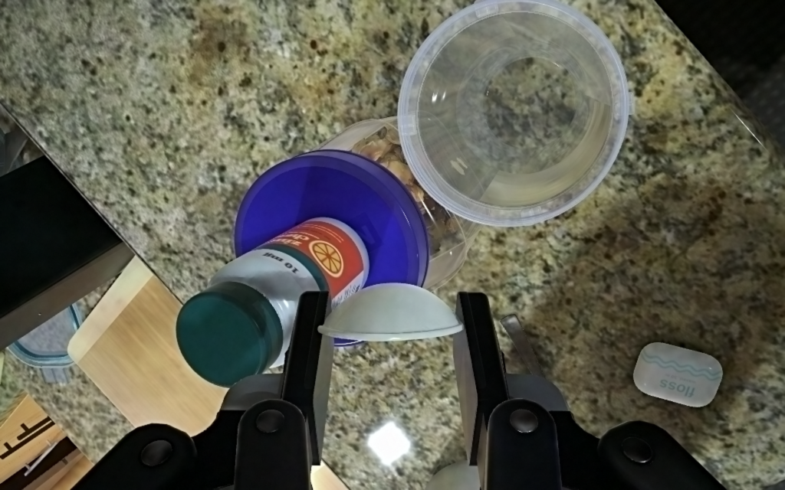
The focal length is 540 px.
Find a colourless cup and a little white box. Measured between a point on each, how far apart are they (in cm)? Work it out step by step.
Colourless cup: pixel (550, 155), depth ≈ 38.3 cm
Little white box: pixel (657, 380), depth ≈ 42.1 cm
Offset in the image plane ≈ 19.4 cm
Depth offset = 42.1 - 38.3 = 3.8 cm
Distance = √(offset in the image plane² + depth offset²) = √(19.4² + 3.8²) = 19.8 cm
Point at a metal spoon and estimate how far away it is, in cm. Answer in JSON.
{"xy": [523, 346], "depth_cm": 46.4}
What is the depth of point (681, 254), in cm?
41.0
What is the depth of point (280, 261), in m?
0.226
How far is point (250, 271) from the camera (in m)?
0.217
